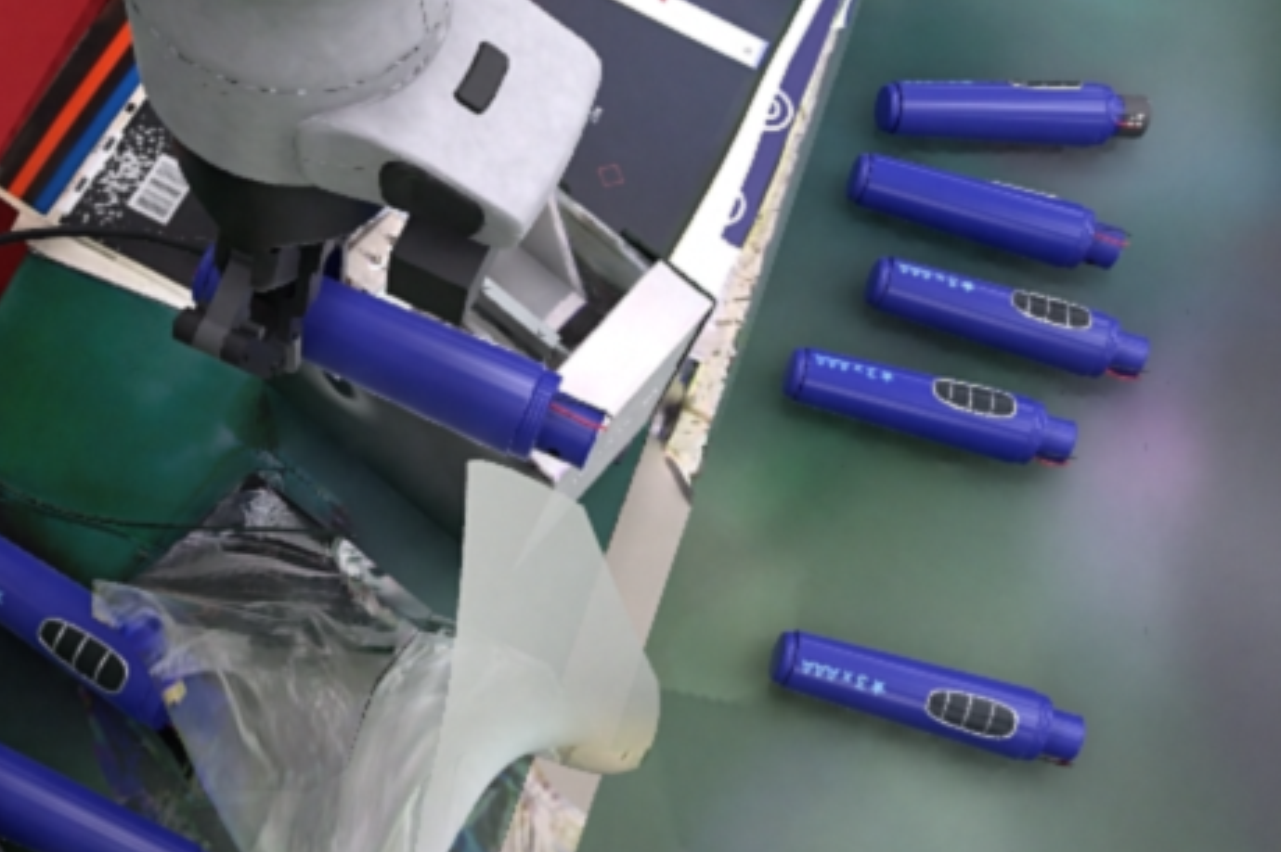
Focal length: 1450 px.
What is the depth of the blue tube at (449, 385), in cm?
58.3
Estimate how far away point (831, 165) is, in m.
0.91
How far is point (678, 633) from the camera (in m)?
0.79
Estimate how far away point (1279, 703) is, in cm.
84.8
